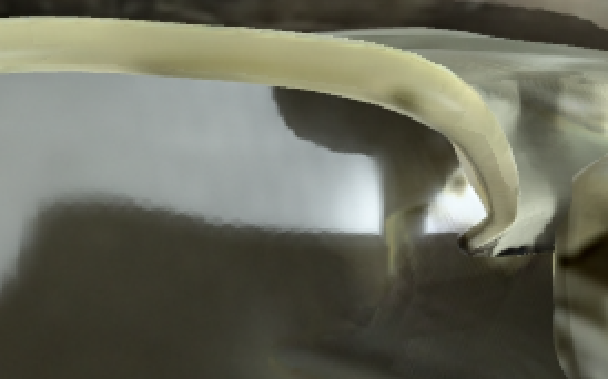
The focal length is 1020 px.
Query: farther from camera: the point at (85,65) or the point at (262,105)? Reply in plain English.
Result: The point at (262,105).
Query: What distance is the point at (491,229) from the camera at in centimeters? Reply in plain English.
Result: The camera is 17 centimeters from the point at (491,229).
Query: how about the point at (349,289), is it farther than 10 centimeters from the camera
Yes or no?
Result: Yes
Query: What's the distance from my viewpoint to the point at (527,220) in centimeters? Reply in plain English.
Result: Around 18 centimeters.
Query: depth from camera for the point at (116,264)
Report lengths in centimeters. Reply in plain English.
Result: Somewhere near 21 centimeters.
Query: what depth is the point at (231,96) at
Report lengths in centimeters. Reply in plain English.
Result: Close to 22 centimeters.
